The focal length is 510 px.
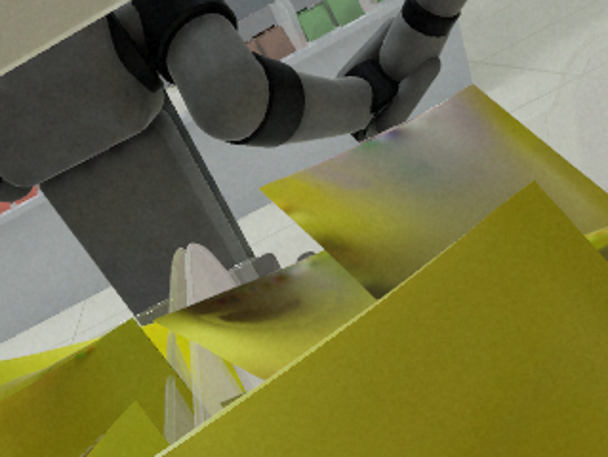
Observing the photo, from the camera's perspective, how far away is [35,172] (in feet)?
1.815

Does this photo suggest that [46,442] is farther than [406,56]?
No

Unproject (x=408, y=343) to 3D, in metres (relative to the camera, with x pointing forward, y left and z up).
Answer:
(0.068, -0.014, -0.016)

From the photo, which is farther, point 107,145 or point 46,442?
point 107,145

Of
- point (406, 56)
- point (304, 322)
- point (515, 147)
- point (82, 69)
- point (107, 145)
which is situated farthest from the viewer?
point (406, 56)

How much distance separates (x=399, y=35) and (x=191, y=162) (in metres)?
0.288

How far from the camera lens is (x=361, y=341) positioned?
0.069 meters

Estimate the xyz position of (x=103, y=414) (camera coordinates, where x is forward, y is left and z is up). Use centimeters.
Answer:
(15.1, 6.4, -5.9)

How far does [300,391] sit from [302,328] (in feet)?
0.356

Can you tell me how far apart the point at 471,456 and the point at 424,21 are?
2.080 feet

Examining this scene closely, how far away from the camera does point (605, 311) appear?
0.259ft

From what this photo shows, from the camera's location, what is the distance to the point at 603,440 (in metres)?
0.070

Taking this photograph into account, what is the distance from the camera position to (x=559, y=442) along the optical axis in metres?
0.068

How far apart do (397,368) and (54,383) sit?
12.7cm

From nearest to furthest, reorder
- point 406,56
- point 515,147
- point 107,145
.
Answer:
point 515,147 < point 107,145 < point 406,56

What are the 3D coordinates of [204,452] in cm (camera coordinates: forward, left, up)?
(6.7, 1.4, -3.2)

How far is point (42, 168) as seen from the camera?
55.2 centimetres

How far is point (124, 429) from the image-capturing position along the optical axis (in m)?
0.113

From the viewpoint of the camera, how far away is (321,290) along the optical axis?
0.574 ft

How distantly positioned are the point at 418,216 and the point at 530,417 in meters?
0.055

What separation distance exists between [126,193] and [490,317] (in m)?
0.577

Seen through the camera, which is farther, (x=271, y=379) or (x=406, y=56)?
(x=406, y=56)

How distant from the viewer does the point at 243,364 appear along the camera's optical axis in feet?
0.623
